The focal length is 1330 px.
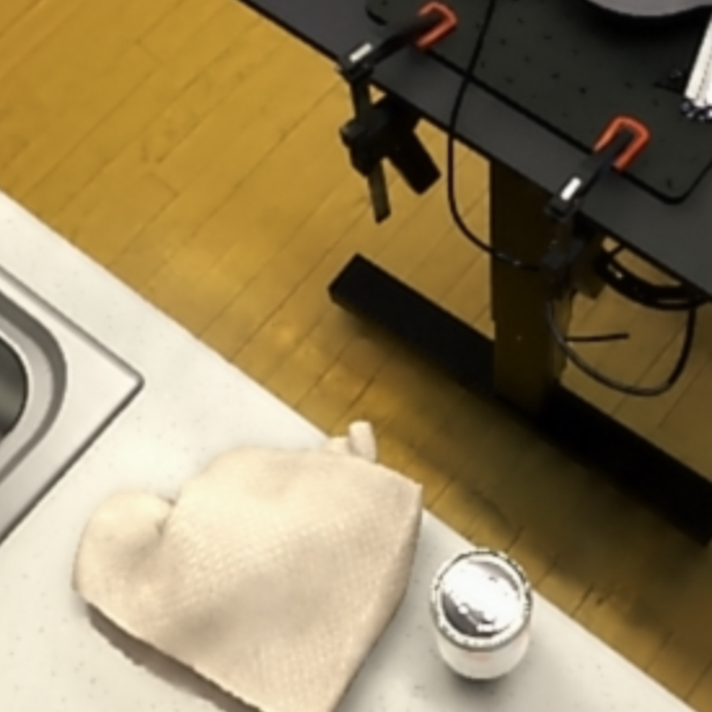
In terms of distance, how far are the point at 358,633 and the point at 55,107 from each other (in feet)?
4.732

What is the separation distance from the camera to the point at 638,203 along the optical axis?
3.195 ft

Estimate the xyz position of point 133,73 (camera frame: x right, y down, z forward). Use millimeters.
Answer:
(-336, -432, 2068)

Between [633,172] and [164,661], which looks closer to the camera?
[164,661]

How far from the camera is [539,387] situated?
1601 mm

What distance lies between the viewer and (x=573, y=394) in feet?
5.606

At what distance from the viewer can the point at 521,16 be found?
3.390 ft

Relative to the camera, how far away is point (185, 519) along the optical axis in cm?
80.7

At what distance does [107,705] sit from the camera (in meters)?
0.831

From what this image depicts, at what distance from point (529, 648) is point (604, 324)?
1.066 meters

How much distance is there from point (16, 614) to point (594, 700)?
363 millimetres

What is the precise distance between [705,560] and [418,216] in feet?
2.096

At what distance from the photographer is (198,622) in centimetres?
79.6

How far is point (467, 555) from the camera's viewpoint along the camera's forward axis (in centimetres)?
73.8

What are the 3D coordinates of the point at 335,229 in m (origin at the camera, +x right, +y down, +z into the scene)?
(-0.028, -0.184, 1.930)
